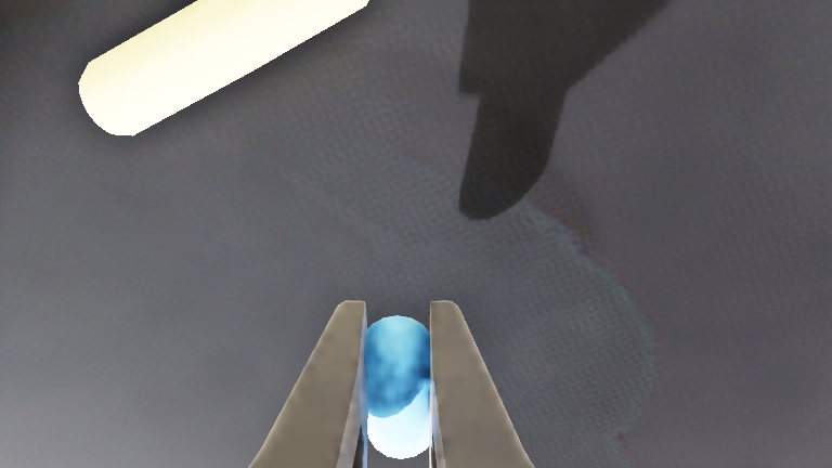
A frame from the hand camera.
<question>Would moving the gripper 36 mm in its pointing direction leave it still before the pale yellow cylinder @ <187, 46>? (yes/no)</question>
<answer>No</answer>
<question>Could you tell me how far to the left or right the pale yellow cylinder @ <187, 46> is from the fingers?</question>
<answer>24 mm left</answer>
